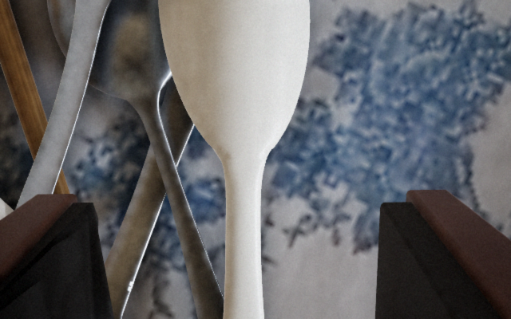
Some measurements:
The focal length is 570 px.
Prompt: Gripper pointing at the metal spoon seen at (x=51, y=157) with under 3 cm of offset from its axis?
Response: No

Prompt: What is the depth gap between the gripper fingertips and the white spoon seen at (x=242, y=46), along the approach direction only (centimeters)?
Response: 5.7 cm

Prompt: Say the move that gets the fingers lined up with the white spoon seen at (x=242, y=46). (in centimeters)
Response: Left: 0.2 cm, up: 2.5 cm

